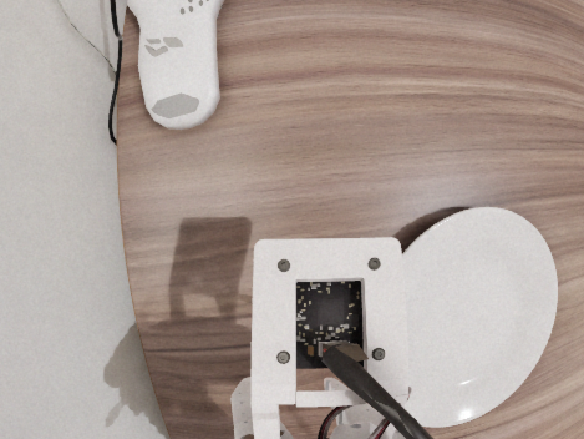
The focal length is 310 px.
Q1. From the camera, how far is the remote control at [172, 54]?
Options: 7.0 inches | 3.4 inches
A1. 7.0 inches

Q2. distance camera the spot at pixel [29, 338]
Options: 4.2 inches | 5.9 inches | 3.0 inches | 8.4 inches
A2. 4.2 inches

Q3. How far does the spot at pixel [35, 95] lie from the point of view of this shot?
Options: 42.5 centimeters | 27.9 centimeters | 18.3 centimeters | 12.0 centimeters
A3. 12.0 centimeters

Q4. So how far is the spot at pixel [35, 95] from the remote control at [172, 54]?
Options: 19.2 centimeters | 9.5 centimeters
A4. 9.5 centimeters

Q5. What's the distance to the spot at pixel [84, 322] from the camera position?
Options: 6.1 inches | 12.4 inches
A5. 6.1 inches

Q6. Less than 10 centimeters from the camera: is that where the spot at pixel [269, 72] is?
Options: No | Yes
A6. No

